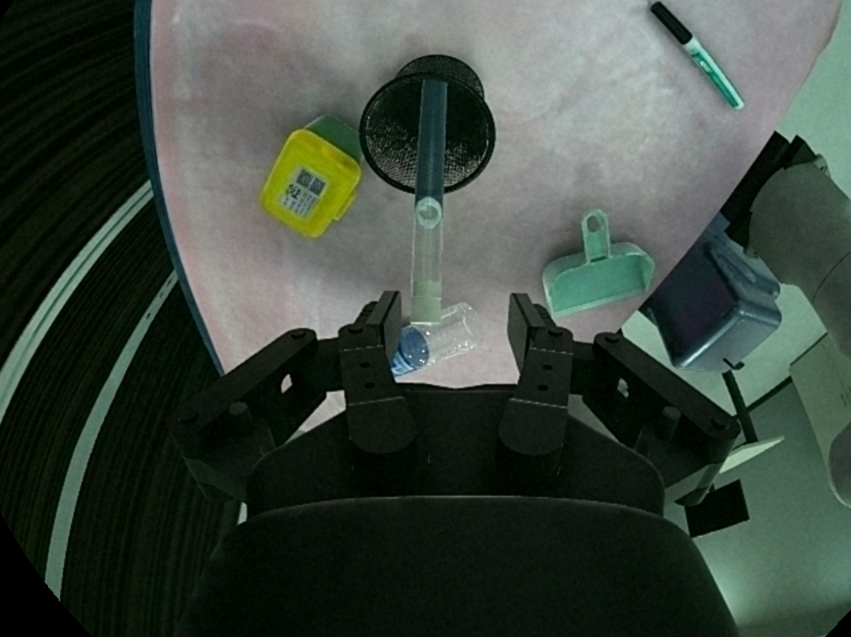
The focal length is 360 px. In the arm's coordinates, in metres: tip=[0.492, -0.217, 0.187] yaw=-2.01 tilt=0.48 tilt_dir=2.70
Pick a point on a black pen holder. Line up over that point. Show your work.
Black pen holder: pixel (475, 120)
Going straight down, the gripper lands at: (456, 127)
Error right in the image ≈ 0.017 m
Error up in the image ≈ 0.008 m
Image right, in the arm's axes = (cos(yaw), sin(yaw)) = (cos(-2.01), sin(-2.01)) = (-0.425, -0.905)
Image up, in the arm's axes = (-sin(yaw), cos(yaw)) = (0.905, -0.425)
Move = error right · image right + error up · image up = 0.017 · (-0.425, -0.905) + 0.008 · (0.905, -0.425) = (0.000, -0.019) m
New position = tip + move = (0.492, -0.217) + (0.000, -0.019) = (0.492, -0.236) m
Length of the move = √(0.000² + (-0.019)²) = 0.019 m
Already lined up (within 0.02 m)? 0.019 < 0.02, so yes
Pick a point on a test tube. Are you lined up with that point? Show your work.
Test tube: pixel (434, 99)
Going straight down, the gripper lands at: (456, 127)
Error right in the image ≈ -0.017 m
Error up in the image ≈ 0.042 m
Image right, in the arm's axes = (cos(yaw), sin(yaw)) = (cos(-2.01), sin(-2.01)) = (-0.425, -0.905)
Image up, in the arm's axes = (-sin(yaw), cos(yaw)) = (0.905, -0.425)
Move = error right · image right + error up · image up = -0.017 · (-0.425, -0.905) + 0.042 · (0.905, -0.425) = (0.045, -0.002) m
New position = tip + move = (0.492, -0.217) + (0.045, -0.002) = (0.537, -0.219) m
Length of the move = √(0.045² + (-0.002)²) = 0.045 m
Lined up (within 0.02 m)? 0.045 ≥ 0.02, so no
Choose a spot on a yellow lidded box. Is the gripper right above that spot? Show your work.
Yellow lidded box: pixel (326, 124)
Going straight down, the gripper lands at: (456, 127)
Error right in the image ≈ -0.110 m
Error up in the image ≈ 0.018 m
Image right, in the arm's axes = (cos(yaw), sin(yaw)) = (cos(-2.01), sin(-2.01)) = (-0.425, -0.905)
Image up, in the arm's axes = (-sin(yaw), cos(yaw)) = (0.905, -0.425)
Move = error right · image right + error up · image up = -0.110 · (-0.425, -0.905) + 0.018 · (0.905, -0.425) = (0.063, 0.092) m
New position = tip + move = (0.492, -0.217) + (0.063, 0.092) = (0.555, -0.125) m
Length of the move = √(0.063² + 0.092²) = 0.112 m
Lined up (within 0.02 m)? 0.112 ≥ 0.02, so no
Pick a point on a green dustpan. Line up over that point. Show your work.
Green dustpan: pixel (611, 281)
Going straight down, the gripper lands at: (456, 127)
Error right in the image ≈ 0.211 m
Error up in the image ≈ -0.199 m
Image right, in the arm's axes = (cos(yaw), sin(yaw)) = (cos(-2.01), sin(-2.01)) = (-0.425, -0.905)
Image up, in the arm's axes = (-sin(yaw), cos(yaw)) = (0.905, -0.425)
Move = error right · image right + error up · image up = 0.211 · (-0.425, -0.905) + (-0.199) · (0.905, -0.425) = (-0.270, -0.106) m
New position = tip + move = (0.492, -0.217) + (-0.270, -0.106) = (0.222, -0.323) m
Length of the move = √((-0.270)² + (-0.106)²) = 0.290 m
Already lined up (within 0.02 m)? 0.290 ≥ 0.02, so no
